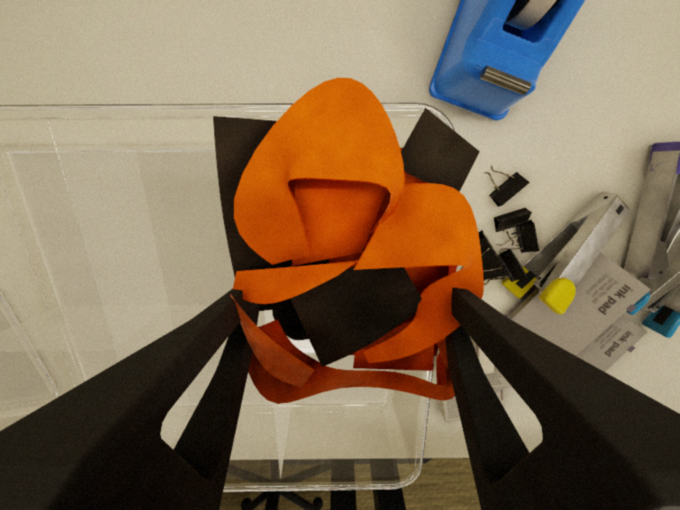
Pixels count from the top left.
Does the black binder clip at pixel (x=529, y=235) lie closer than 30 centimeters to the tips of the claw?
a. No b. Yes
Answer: b.
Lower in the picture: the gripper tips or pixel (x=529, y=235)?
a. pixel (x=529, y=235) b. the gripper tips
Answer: b.
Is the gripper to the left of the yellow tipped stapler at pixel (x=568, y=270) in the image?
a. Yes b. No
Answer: a.
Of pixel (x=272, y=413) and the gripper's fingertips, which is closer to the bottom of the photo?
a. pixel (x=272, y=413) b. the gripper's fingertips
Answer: a.
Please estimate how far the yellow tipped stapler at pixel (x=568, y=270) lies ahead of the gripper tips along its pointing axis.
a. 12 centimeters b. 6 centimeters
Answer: b.
